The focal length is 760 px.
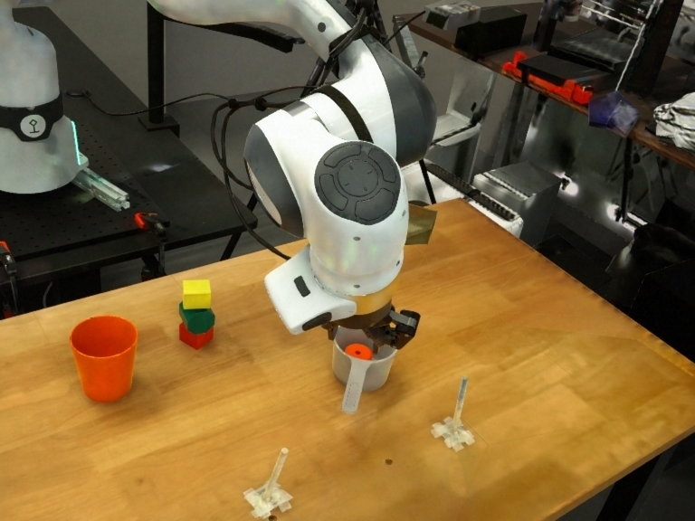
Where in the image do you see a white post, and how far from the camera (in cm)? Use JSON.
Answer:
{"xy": [265, 503], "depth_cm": 82.4}

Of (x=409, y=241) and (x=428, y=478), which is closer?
(x=409, y=241)

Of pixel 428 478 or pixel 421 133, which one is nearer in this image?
pixel 421 133

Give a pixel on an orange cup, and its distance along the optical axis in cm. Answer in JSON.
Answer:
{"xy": [99, 340], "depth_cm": 93.2}

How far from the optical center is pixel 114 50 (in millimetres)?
2529

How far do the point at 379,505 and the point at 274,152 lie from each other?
428mm

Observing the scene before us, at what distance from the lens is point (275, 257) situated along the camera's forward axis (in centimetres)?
121.5

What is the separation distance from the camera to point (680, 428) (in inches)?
39.92

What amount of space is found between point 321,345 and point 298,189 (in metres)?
0.457

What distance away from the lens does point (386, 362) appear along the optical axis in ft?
3.171

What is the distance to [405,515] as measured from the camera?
0.840 metres

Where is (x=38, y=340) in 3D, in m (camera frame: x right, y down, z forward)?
(-0.404, 0.105, 0.988)

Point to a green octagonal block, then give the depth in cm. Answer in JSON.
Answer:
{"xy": [193, 323], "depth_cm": 98.2}

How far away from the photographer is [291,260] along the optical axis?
28.53 inches

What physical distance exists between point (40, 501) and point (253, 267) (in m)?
0.493

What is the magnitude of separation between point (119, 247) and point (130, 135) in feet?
1.317

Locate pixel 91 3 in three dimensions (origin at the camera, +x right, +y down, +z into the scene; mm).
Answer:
(-812, -817, 2403)

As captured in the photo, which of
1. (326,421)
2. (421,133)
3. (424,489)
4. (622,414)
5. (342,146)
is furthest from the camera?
(622,414)

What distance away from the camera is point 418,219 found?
778 millimetres

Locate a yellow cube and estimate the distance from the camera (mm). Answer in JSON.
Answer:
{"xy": [200, 290], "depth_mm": 969}

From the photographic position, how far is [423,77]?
1.175 m
